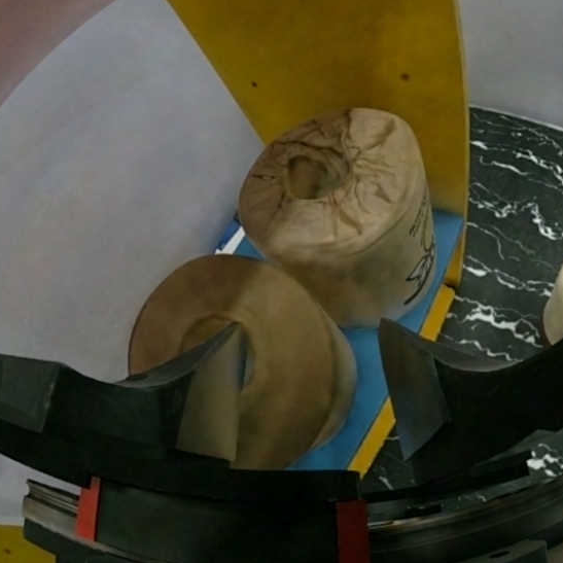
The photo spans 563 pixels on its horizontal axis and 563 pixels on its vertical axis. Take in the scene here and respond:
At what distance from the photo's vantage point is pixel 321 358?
0.417 ft

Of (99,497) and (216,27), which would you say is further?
(216,27)

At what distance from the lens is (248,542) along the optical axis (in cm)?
2.2

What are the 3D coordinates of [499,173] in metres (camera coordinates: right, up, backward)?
(0.325, 0.167, -0.376)

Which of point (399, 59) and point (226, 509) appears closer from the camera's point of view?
point (226, 509)

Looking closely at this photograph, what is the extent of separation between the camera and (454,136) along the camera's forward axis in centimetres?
16.4

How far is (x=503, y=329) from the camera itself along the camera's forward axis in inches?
11.58

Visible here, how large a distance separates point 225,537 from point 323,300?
0.168 m

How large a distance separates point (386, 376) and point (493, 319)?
263 mm

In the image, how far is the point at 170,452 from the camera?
0.067m

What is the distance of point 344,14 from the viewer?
0.420ft

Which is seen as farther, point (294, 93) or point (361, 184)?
point (294, 93)

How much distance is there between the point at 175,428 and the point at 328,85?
0.709 ft

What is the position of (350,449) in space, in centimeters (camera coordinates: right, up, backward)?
(4.5, -11.6, -19.2)

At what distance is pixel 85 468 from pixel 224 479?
0.017m

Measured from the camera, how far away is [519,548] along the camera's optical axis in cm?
1.8

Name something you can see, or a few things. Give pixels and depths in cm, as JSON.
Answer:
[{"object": "brown paper roll", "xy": [341, 168], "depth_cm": 17.1}]

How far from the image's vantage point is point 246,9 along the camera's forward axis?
0.153m
